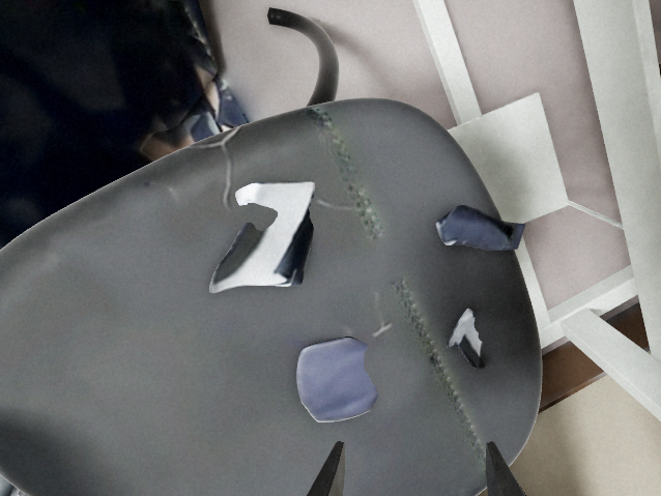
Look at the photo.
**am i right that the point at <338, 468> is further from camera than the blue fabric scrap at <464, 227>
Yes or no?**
no

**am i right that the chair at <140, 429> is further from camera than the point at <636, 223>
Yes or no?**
no

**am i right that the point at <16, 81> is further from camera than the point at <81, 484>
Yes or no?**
yes

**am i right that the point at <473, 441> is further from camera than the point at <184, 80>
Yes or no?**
no

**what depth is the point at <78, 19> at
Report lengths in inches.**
I'd estimate 22.9 inches.

